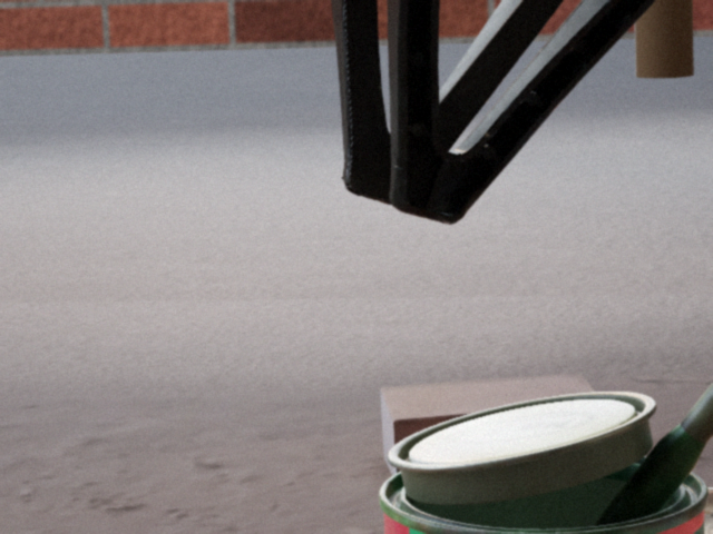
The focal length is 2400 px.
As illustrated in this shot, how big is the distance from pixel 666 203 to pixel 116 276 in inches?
20.88

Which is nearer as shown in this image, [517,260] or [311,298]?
[311,298]

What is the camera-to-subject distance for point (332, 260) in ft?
6.011

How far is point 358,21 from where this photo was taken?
509 mm

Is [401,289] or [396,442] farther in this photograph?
[401,289]

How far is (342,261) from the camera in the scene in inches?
71.85

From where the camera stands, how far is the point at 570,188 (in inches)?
86.35

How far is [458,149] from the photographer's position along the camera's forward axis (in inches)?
18.88

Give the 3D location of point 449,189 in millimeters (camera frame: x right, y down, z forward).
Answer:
(19, -15, 480)

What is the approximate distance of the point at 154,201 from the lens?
7.259ft

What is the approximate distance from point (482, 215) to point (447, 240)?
0.141m

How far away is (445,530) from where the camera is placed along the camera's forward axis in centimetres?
63.2

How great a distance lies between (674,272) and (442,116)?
122.6 cm

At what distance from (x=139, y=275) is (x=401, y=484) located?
113.0 centimetres

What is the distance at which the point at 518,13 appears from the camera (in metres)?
0.518

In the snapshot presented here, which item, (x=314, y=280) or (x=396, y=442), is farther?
(x=314, y=280)

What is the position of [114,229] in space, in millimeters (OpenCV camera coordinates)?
(-206, -32, 2043)
